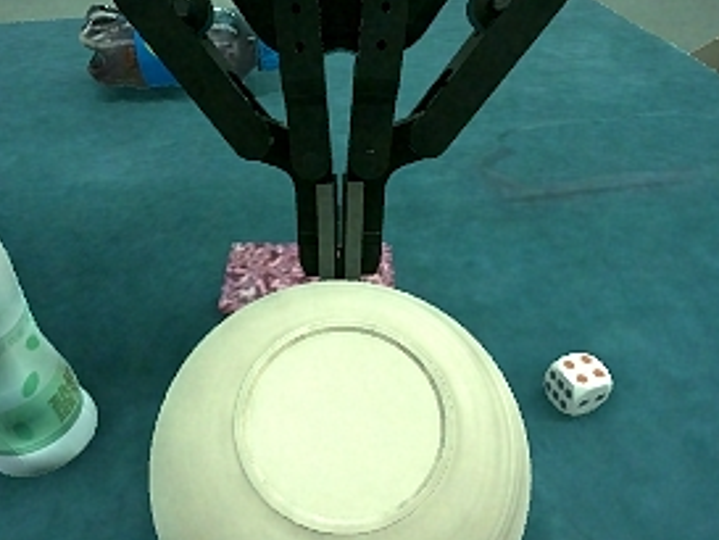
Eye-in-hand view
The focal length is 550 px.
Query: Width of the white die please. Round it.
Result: Around 1 in.
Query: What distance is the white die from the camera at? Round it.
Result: Around 8 in.
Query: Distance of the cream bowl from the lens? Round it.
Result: Around 5 in.
